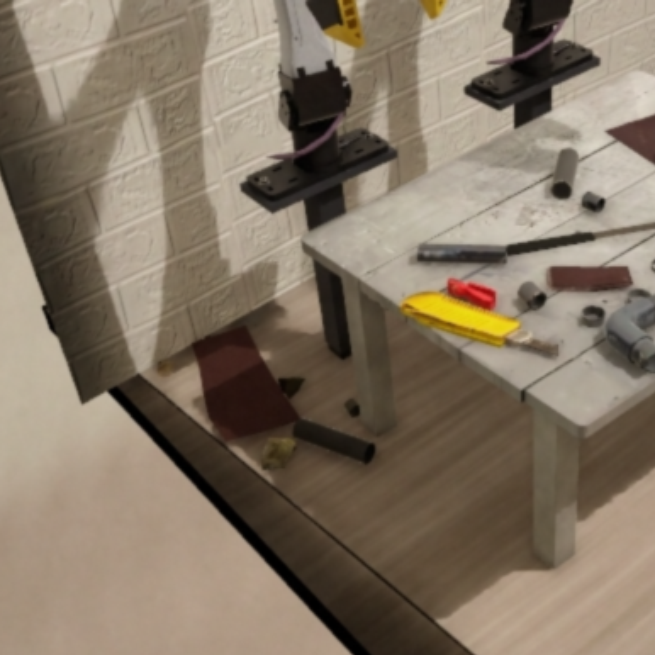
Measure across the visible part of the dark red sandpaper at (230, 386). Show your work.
True size ≈ 10.9 cm
Edges: (203, 395), (271, 373)
Size in the image = √((271 − 203)² + (395 − 373)²) = 71 px
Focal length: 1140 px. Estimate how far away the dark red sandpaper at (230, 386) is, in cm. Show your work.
Depth = focal length × true size / size in the image = 1140 × 10.9 / 71 = 175.0 cm
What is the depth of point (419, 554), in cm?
146.9
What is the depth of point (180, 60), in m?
1.573
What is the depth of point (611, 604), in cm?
138.8
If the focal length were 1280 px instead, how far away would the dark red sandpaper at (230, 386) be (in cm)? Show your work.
Depth = focal length × true size / size in the image = 1280 × 10.9 / 71 = 196.5 cm
